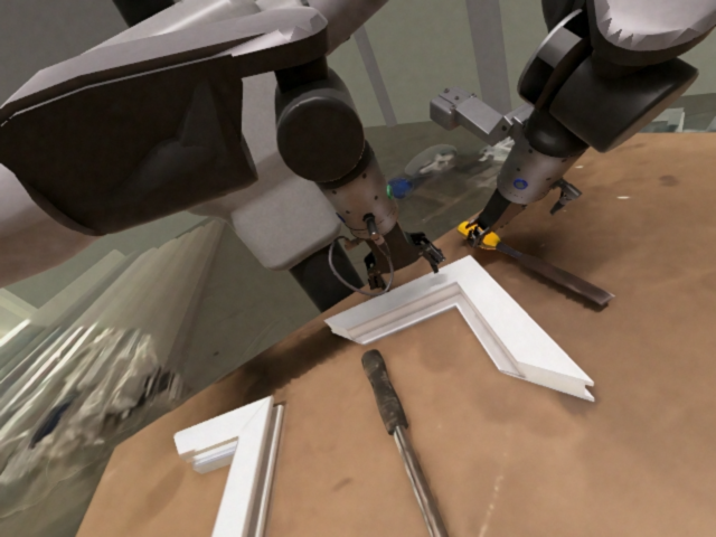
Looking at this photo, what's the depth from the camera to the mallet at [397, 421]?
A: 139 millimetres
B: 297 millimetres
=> B
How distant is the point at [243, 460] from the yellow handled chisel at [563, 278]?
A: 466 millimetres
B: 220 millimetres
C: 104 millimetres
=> A
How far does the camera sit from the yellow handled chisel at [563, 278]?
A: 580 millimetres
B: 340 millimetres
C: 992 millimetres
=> B
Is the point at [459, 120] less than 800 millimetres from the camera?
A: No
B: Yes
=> B
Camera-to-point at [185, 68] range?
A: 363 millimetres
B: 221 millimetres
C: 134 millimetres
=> C
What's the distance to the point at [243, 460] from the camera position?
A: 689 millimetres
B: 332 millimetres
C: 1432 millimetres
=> B
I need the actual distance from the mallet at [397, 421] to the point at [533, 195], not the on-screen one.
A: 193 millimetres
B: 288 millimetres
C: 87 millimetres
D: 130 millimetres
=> B
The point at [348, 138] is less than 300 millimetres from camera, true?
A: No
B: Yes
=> B
